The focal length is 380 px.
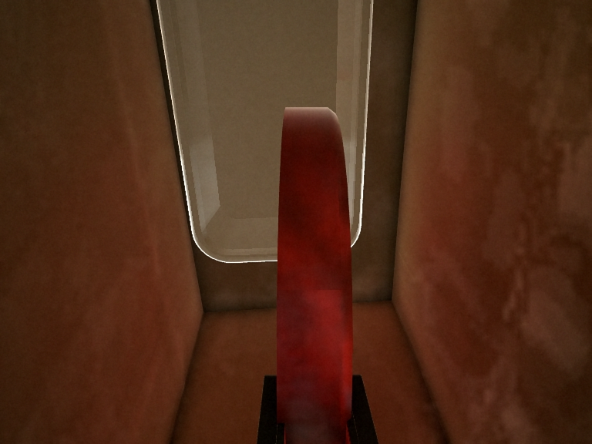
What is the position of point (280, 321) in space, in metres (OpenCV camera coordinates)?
(-0.004, 0.025, 0.097)

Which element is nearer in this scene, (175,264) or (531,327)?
(531,327)

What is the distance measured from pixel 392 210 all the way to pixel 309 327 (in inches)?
9.26

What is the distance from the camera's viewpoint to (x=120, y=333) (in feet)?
0.598

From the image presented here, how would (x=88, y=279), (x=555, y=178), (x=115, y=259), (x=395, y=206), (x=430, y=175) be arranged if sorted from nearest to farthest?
(x=555, y=178)
(x=88, y=279)
(x=115, y=259)
(x=430, y=175)
(x=395, y=206)

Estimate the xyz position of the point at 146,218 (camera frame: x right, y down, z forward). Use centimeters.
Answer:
(-8.7, -0.2, 22.3)

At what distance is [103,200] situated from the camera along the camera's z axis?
6.78 inches

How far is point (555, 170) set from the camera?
0.388ft

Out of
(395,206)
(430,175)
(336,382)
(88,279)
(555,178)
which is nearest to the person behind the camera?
(336,382)

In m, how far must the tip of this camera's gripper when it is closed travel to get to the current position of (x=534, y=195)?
0.100

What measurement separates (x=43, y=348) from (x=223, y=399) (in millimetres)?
159

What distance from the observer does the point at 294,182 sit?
0.355 ft

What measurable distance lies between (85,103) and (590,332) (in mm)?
197

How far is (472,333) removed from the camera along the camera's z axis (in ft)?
0.606

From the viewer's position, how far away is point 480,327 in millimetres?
176

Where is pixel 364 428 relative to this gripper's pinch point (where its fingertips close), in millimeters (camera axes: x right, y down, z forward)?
(12, -4, -25)

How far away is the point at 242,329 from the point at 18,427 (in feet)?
0.723

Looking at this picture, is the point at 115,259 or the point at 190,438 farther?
the point at 190,438

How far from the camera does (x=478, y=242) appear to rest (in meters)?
0.174

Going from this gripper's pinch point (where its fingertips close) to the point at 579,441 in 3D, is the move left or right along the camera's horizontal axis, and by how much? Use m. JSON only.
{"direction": "right", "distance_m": 0.081}

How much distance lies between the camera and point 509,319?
5.92 inches

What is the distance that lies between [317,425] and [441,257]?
0.150m

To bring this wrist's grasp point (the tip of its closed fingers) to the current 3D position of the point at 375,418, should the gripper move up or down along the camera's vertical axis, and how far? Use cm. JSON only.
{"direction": "down", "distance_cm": 6.4}

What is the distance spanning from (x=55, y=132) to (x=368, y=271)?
0.264m

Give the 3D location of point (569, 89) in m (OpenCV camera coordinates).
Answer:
(0.078, -0.038, 0.109)

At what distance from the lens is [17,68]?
11.9 cm

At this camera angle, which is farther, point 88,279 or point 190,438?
point 190,438
